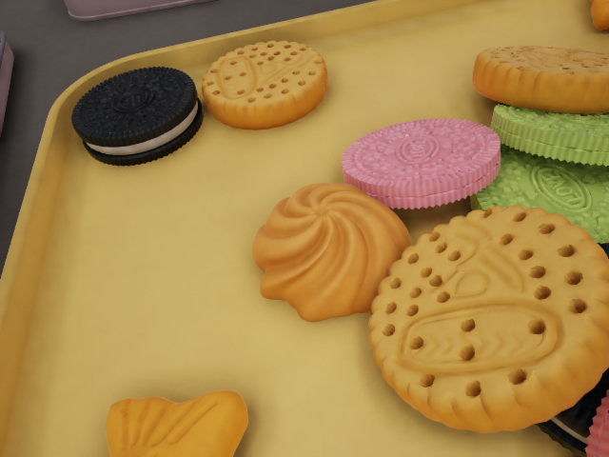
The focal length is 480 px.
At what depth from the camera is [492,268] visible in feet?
0.32

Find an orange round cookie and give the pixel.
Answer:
(282, 73)

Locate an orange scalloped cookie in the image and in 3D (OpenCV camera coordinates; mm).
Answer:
[311, 253], at (2, 6, 116)

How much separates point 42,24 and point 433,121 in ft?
0.81

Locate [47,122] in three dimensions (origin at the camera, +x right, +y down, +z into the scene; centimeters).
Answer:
(-9.3, -3.8, 17.4)

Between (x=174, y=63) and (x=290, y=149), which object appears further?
(x=174, y=63)

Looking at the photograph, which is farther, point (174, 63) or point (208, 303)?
point (174, 63)

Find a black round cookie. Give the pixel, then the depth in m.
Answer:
[130, 107], 0.174 m

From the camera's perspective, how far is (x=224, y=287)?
0.13 meters

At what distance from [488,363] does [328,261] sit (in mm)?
44

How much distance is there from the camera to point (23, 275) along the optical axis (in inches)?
5.09

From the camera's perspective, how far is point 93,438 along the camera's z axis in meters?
0.11

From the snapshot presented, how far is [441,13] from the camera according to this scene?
21.3 cm

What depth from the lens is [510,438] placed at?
3.79 inches

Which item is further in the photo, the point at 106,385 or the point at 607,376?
the point at 106,385

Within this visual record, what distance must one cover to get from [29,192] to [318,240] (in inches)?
3.69

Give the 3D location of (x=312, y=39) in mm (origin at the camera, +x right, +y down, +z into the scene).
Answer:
(4, -82, 209)

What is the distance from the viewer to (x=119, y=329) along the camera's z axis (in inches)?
4.95

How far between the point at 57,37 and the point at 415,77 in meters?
0.20

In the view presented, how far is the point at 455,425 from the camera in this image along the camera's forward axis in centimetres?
8.7

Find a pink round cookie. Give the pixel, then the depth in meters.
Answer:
(431,158), 0.132 meters
